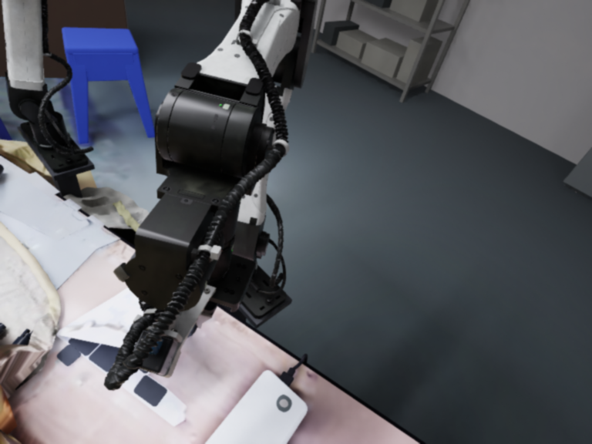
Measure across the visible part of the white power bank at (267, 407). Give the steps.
True span ≈ 8.1 cm
Edge pixels: (247, 391), (295, 430)
Span in the image = √((295 − 247)² + (430 − 391)²) = 62 px
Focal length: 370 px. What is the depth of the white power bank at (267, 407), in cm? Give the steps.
Depth = focal length × true span / span in the image = 370 × 8.1 / 62 = 48.3 cm
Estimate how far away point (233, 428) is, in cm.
47.7
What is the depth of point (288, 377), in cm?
54.0
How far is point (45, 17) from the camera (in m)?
0.671
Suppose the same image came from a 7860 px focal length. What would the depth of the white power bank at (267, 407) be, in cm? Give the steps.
Depth = focal length × true span / span in the image = 7860 × 8.1 / 62 = 1026.9 cm
